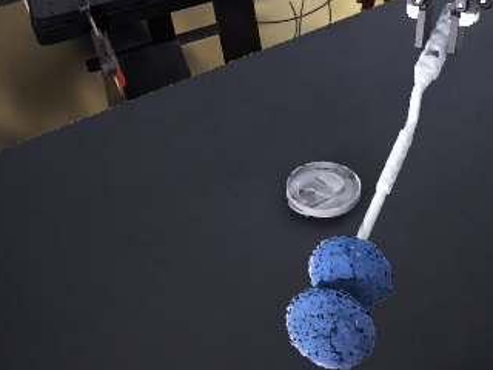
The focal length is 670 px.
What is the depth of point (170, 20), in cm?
232.0
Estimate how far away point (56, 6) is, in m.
0.98
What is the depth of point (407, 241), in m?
0.73
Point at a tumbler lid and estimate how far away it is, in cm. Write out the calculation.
Position in the image: (315, 191)
Edges: (286, 189), (360, 189)
Size in the image = 360 - 286 = 74 px
True size ≈ 8.7 cm
Depth = focal length · true size / size in the image = 670 · 8.7 / 74 = 78.8 cm
